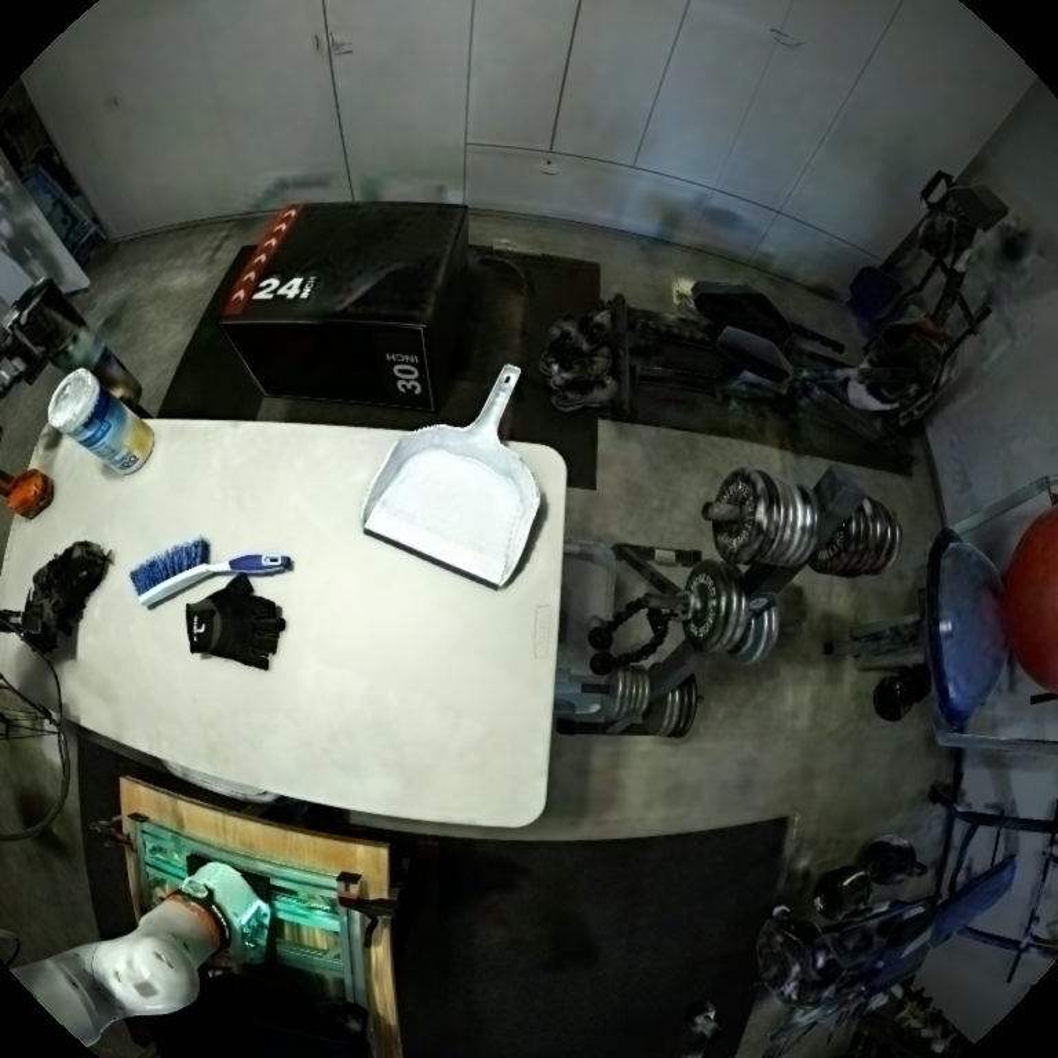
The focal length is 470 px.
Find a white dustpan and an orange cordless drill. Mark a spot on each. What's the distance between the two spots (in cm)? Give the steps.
White dustpan: pixel (429, 474), depth ≈ 72.4 cm
Orange cordless drill: pixel (28, 485), depth ≈ 55.5 cm
Offset in the image plane ≈ 85.4 cm
Depth offset = 72.4 − 55.5 = 16.9 cm
Total distance = √(offset in the image plane² + depth offset²) = √(85.4² + 16.9²) = 87.1 cm
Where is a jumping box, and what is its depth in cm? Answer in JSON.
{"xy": [375, 303], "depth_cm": 124.3}
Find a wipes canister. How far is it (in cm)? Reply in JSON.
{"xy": [121, 431], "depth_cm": 58.3}
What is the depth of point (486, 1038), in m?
1.022
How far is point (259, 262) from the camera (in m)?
1.268
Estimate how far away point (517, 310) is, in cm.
190.2
